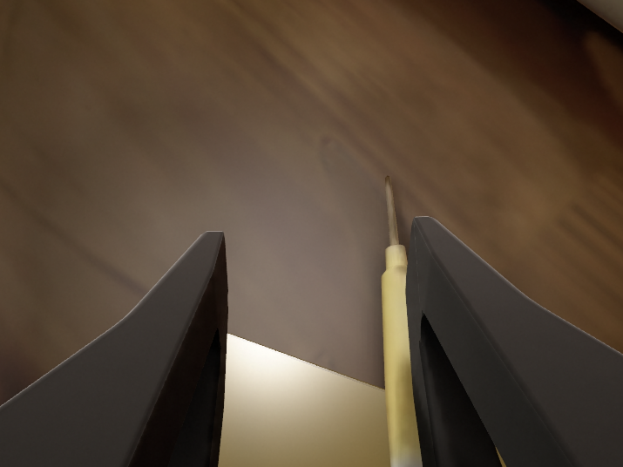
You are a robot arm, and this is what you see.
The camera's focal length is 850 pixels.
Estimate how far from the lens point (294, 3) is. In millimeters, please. Its depth is about 203 mm.
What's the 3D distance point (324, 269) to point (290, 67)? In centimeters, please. I'd say 4.9 cm.
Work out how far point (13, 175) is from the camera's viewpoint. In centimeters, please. That's 18.9 cm.
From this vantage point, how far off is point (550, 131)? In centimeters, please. The depth is 19.3 cm.
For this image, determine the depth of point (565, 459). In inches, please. Around 2.4 in.
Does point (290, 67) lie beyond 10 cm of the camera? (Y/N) Y
